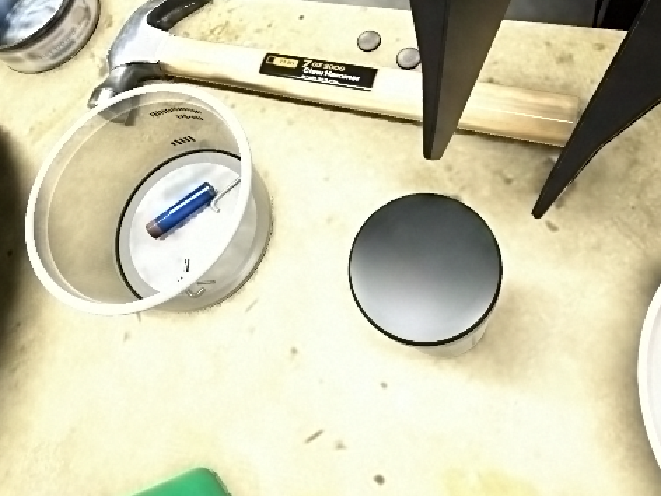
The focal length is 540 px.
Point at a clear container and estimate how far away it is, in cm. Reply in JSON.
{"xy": [84, 206], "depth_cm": 29.9}
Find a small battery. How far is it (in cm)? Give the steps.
Position in the image: (192, 203)
Opposite edges: (148, 233), (212, 187)
Span in pixels = sqrt((212 - 148)^2 + (233 - 187)^2) = 79 px
Actual span ≈ 4.5 cm
Depth = focal length * actual span / span in pixels = 540 * 4.5 / 79 = 30.8 cm
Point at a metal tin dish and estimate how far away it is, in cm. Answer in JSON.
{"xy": [51, 21], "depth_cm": 36.0}
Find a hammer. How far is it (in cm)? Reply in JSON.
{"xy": [130, 53], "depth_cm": 34.6}
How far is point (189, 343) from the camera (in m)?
0.291
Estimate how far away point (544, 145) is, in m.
0.289
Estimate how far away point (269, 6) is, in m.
0.365
